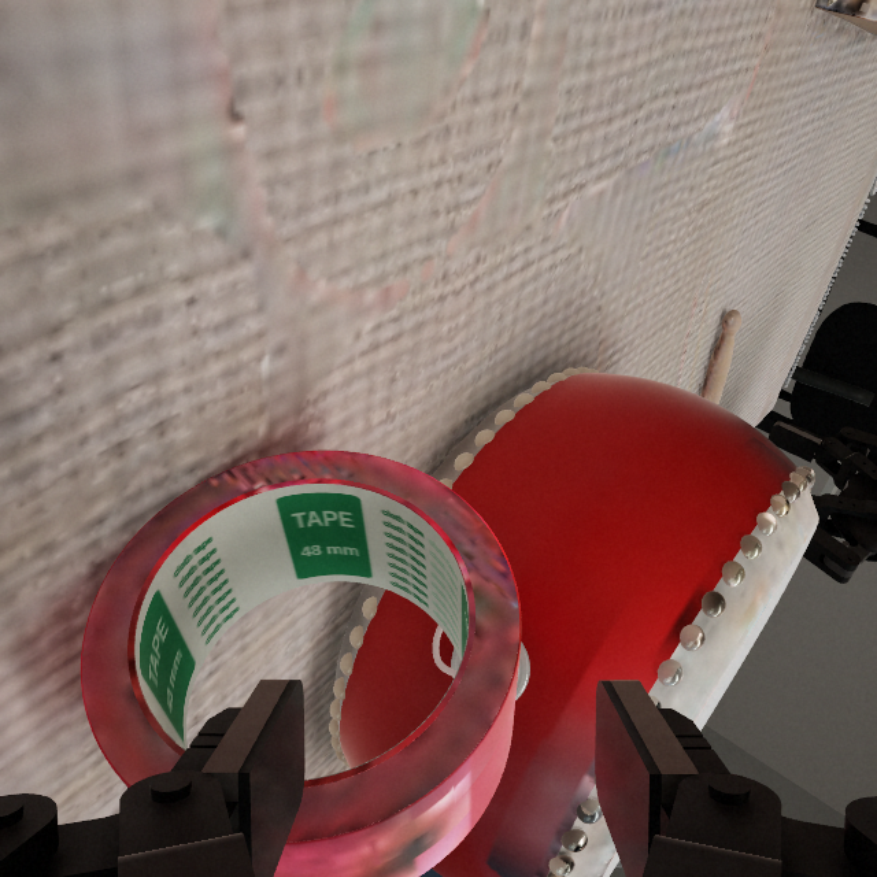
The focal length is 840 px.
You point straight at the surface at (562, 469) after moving 4.1 cm right and 2.7 cm up.
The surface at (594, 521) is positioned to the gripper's right.
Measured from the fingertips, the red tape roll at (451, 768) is 3.3 cm away.
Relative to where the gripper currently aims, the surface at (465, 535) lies 0.4 cm right and 2.2 cm up.
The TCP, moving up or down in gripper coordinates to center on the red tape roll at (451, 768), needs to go 1.8 cm down.
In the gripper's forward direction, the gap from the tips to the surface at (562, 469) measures 16.8 cm.
